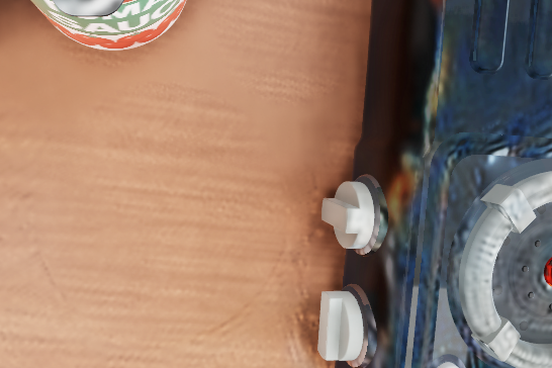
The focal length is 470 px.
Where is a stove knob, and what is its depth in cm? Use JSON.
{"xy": [348, 210], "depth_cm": 18.3}
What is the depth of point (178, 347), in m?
0.207
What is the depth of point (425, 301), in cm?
17.8
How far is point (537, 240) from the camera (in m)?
0.183
